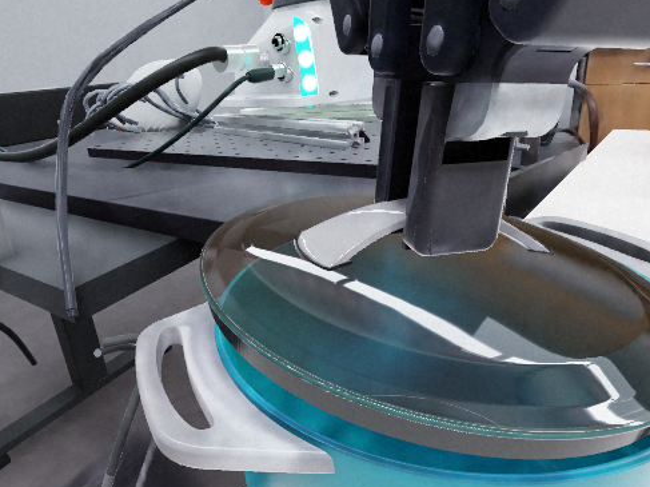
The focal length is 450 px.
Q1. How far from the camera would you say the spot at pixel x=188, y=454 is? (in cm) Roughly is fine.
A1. The range from the camera to the spot at pixel x=188, y=454 is 8 cm.

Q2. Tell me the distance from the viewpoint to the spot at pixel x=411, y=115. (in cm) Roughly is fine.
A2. The camera is separated from the spot at pixel x=411, y=115 by 11 cm.

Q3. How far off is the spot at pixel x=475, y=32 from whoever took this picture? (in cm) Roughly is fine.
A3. Measured from the camera, the spot at pixel x=475, y=32 is 8 cm away.

